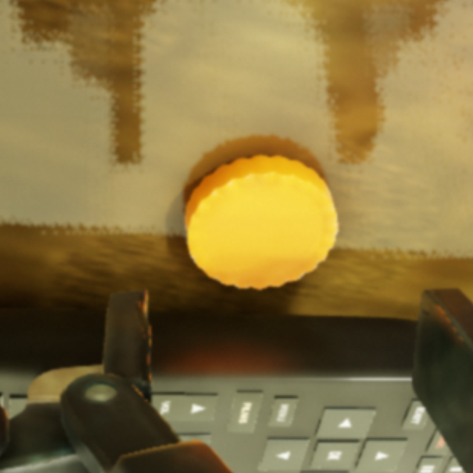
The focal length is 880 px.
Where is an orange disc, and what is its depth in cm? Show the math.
Location: (284, 223)
Endpoints: (186, 234), (335, 209)
Size in pixels = sqrt((335 - 186)^2 + (234 - 209)^2) = 151 px
Actual size: about 3.1 cm
Distance from the camera = focal length * actual size / size in pixels = 880 * 3.1 / 151 = 18.1 cm
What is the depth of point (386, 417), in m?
0.20
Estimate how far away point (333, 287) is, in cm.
20.7
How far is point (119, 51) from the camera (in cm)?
16.8
